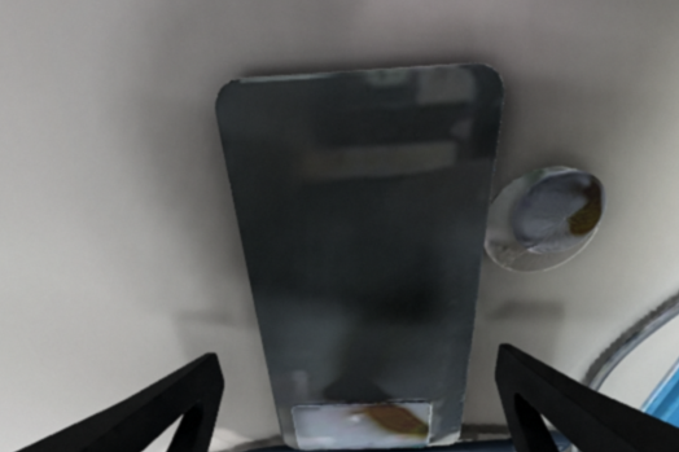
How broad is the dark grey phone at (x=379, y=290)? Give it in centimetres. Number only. 7.3
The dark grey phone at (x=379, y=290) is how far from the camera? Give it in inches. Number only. 4.6
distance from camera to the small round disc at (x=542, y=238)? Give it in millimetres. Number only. 103
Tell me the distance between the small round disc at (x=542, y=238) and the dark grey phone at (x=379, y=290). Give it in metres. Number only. 0.051
